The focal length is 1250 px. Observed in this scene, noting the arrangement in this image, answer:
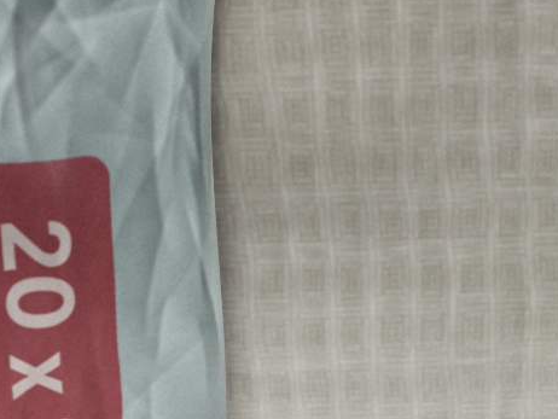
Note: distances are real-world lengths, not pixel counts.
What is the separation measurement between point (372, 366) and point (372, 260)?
0.074 ft

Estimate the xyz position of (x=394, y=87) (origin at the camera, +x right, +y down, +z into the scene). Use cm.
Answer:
(2.1, -2.3, 23.4)

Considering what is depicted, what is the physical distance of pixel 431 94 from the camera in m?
0.235

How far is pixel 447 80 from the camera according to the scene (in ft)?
0.770

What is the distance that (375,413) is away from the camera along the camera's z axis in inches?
9.93

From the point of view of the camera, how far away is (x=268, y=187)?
9.33 inches

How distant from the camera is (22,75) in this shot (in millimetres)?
203

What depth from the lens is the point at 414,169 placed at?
0.239 metres

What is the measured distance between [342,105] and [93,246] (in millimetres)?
54

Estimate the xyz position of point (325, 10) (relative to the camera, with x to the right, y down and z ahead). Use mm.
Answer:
(8, -36, 229)

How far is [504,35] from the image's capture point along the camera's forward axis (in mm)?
234

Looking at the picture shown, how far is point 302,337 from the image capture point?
0.807 feet

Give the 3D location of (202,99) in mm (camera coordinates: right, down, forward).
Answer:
(-14, -19, 222)

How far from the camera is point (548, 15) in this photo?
233 mm
